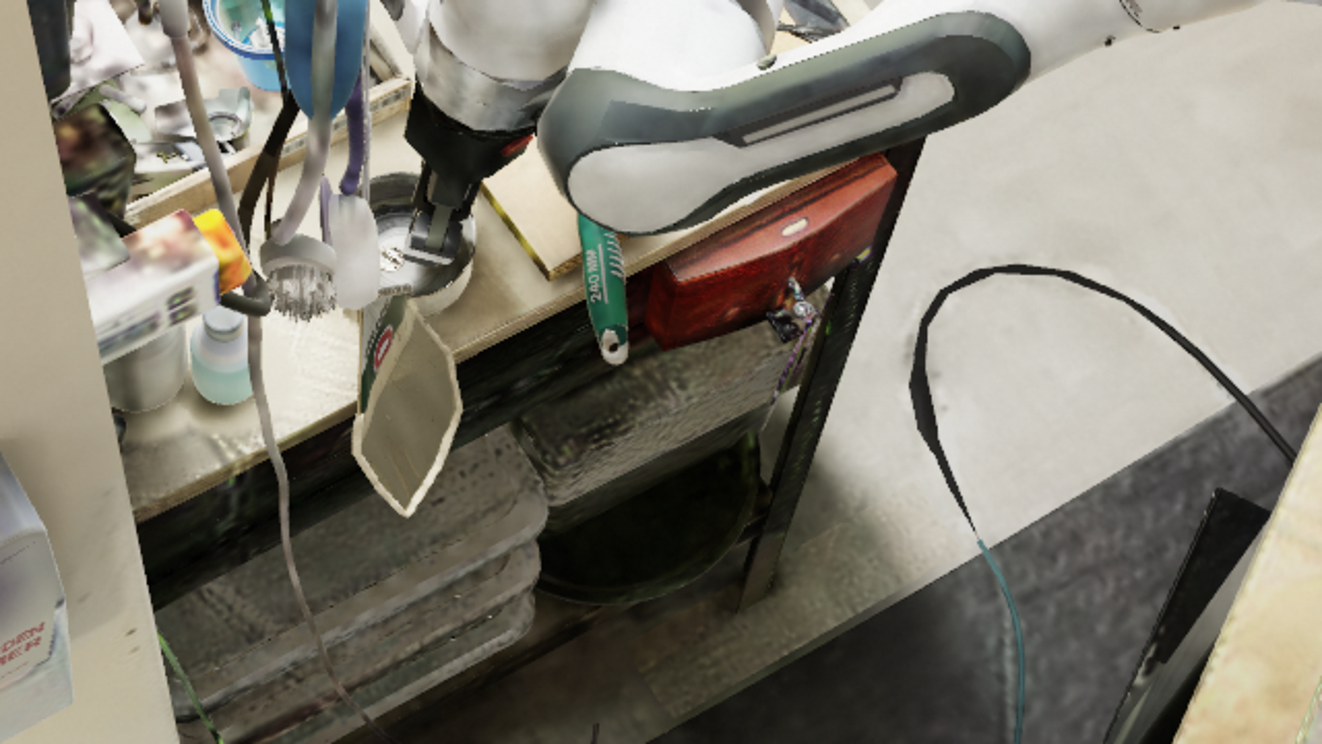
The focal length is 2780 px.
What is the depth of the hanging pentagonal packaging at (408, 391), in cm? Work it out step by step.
Actual size ≈ 13.3 cm
Endpoints: (402, 514), (413, 293)
Size in pixels = √((413 - 402)² + (514 - 293)²) = 221 px
Distance = focal length · actual size / size in pixels = 2780 · 13.3 / 221 = 167.3 cm
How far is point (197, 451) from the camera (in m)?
1.631
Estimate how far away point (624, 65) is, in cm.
138.5
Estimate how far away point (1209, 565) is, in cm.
254.0
